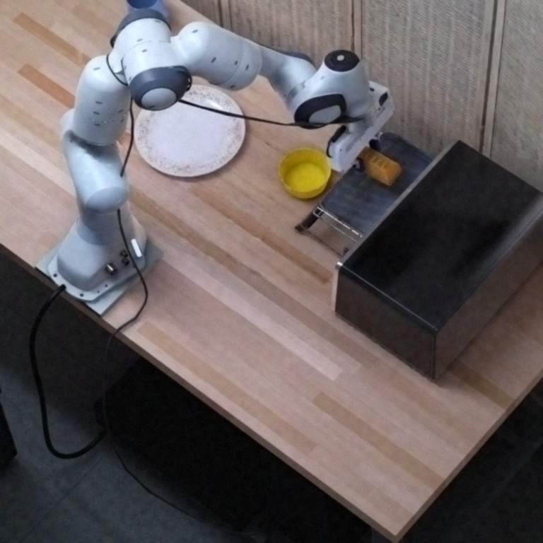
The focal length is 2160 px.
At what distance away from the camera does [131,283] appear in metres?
4.715

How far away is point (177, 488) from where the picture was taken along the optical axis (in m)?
5.335

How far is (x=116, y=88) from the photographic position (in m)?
4.234

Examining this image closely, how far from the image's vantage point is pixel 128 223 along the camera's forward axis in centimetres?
464.8

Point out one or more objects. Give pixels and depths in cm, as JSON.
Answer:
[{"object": "yellow bowl", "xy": [311, 179], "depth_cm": 485.1}, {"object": "metal box", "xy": [474, 253], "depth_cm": 447.1}]

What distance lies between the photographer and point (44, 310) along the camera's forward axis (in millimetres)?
4677

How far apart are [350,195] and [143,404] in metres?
0.970

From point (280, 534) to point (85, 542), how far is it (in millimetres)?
477

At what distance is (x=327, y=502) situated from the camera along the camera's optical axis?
191.35 inches

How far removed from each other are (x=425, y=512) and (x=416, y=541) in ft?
0.256

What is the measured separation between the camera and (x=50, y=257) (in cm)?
476.0

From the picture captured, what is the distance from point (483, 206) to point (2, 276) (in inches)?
64.43

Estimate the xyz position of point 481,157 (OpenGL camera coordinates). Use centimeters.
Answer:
(44.6, 24.3, -459.2)

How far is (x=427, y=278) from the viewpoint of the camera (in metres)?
4.446

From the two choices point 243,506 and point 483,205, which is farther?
point 243,506

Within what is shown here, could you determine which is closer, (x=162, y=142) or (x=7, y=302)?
(x=162, y=142)

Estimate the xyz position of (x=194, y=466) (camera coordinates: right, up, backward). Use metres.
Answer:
(-0.187, -0.475, -5.266)

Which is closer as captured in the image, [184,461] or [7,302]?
[184,461]
